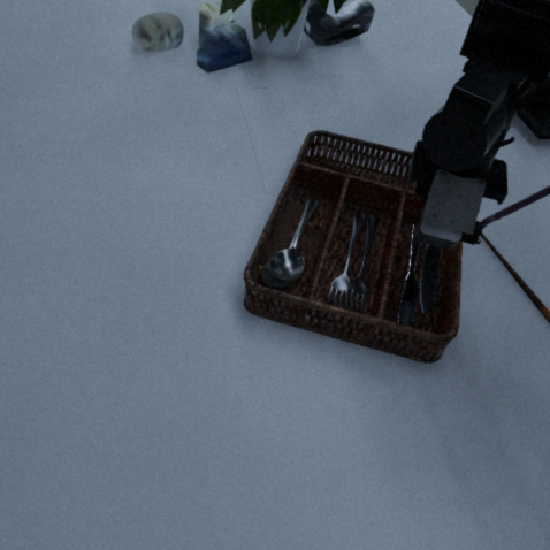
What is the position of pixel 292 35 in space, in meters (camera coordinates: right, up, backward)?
(0.035, 0.459, -1.019)

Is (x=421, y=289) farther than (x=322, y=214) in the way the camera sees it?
No

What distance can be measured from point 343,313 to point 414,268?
0.523 feet

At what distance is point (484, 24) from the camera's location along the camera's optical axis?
454 millimetres

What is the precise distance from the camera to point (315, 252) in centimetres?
68.9

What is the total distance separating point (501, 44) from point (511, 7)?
30 millimetres

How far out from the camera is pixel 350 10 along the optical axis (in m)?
1.085

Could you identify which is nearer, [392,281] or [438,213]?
[438,213]

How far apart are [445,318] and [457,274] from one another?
0.053 m

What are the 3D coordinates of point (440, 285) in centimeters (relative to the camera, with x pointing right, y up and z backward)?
(20.9, -1.4, -66.8)

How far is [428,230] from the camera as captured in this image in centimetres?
52.9

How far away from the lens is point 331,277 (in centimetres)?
66.1

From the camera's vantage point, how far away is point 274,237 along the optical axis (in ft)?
2.299

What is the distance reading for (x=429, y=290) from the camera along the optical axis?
0.581m

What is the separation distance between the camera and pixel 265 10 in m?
0.889

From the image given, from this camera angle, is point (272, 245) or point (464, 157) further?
point (272, 245)

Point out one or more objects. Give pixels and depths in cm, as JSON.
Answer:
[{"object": "silver fork", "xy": [357, 289], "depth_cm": 64.5}, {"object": "silver spoon", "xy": [288, 267], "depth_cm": 65.1}, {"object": "silver knife", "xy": [427, 287], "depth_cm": 58.4}]

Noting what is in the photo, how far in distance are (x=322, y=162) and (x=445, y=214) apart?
320 millimetres
